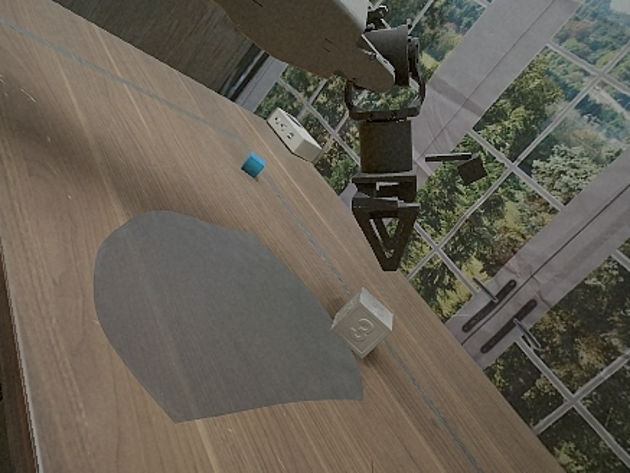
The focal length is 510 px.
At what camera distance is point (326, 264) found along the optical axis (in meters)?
0.764

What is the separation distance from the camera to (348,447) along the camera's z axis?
0.452 meters

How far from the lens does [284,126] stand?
1193 millimetres

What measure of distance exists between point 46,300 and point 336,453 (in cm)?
25.9

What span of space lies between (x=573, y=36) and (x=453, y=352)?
0.582m

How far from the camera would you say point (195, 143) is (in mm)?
790

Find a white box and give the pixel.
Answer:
(297, 136)

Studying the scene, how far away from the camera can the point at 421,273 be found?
976mm

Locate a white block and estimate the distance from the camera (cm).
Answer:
[378, 315], 59.1 cm

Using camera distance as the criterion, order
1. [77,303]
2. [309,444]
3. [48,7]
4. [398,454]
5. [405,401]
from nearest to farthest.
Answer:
[77,303] → [309,444] → [398,454] → [405,401] → [48,7]

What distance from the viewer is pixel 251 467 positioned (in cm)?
36.0

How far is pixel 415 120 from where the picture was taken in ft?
3.451

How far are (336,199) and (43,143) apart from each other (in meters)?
0.686

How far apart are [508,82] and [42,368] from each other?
886 millimetres

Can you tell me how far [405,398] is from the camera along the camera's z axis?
0.599 metres

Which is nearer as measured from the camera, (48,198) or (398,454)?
(48,198)

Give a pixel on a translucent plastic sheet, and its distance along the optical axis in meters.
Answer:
[201, 355], 0.413 meters

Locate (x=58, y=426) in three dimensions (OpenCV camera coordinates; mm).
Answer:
(-143, 106, 289)

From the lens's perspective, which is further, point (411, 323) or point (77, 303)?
point (411, 323)

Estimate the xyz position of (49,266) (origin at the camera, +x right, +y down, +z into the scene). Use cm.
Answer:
(-19.6, 2.2, 38.0)
